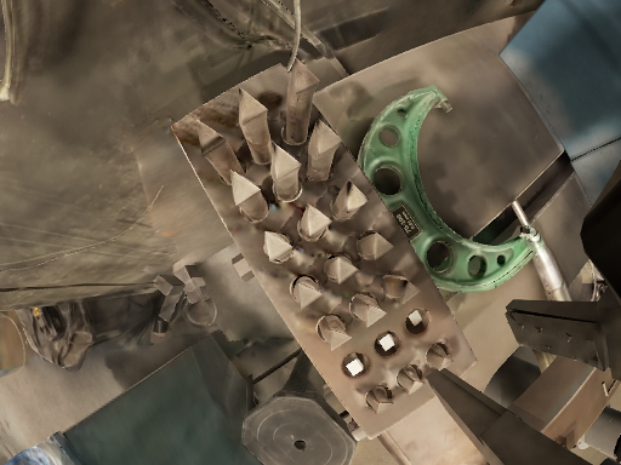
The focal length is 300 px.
Query: Measure the straight-line distance from the spot at pixel 290,118 to the green micrometer at 415,214. In cm, please. Round it.
Result: About 10 centimetres, straight-line.
Query: What's the range from the camera to the spot at pixel 244,0, in cm? Round it.
Result: It's 21 centimetres away.
Query: Does the spot at pixel 290,118 sit beyond the 20 centimetres mark from the camera?
Result: no
Query: is the spot at pixel 346,397 more distant from the lens than the green micrometer at 415,214
Result: no
Query: Tell me if the spot at pixel 80,274 is beyond 30 centimetres from the camera.
Result: yes
